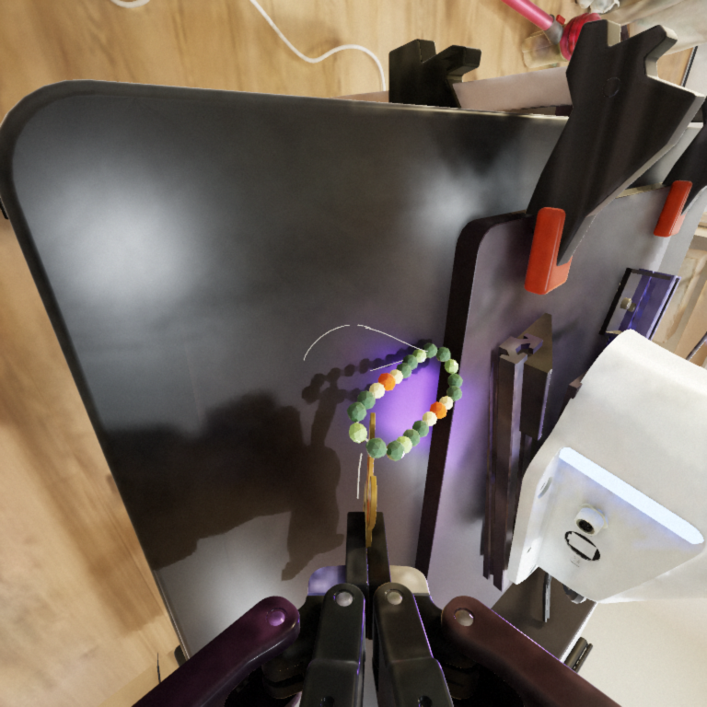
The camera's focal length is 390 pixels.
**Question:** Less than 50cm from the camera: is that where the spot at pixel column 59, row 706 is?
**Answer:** No

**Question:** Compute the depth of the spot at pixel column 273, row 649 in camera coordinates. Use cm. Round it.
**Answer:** Approximately 10cm

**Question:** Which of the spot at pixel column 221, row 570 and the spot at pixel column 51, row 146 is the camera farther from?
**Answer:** The spot at pixel column 221, row 570

